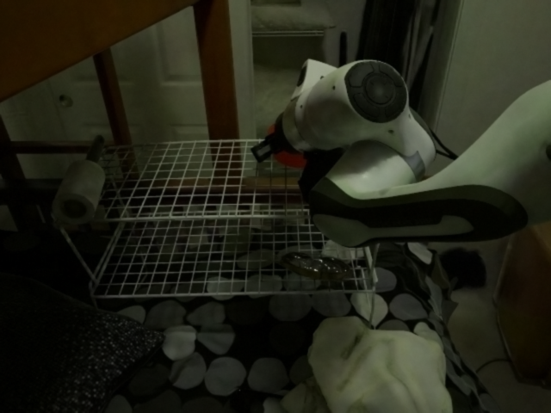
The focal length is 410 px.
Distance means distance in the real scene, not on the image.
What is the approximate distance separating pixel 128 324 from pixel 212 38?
25.72 inches

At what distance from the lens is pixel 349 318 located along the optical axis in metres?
0.811

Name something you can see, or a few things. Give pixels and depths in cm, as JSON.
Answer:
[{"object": "clear plastic package", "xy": [321, 268], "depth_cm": 78.3}, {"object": "white wire shelf rack", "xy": [368, 264], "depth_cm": 80.5}, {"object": "lint roller", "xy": [75, 200], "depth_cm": 63.0}]

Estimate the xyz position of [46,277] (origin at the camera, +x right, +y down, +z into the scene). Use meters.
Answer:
(-0.614, 0.191, 1.098)

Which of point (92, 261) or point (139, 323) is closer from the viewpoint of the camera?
point (139, 323)

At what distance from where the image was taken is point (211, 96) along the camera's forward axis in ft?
3.323

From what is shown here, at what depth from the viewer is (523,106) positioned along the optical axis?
12.24 inches

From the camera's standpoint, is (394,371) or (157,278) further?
(157,278)

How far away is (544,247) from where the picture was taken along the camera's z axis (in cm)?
140.9

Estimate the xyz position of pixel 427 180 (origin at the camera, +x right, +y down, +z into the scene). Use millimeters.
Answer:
(135, -23, 364)

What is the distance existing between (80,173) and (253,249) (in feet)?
1.888

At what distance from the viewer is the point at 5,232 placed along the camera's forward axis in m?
1.253

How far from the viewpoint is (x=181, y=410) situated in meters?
0.729

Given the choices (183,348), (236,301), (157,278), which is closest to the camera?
(183,348)

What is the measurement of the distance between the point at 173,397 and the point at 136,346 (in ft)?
0.414

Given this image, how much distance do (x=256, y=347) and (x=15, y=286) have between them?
510 millimetres

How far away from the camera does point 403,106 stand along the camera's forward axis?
434 mm

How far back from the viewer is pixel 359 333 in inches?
30.85
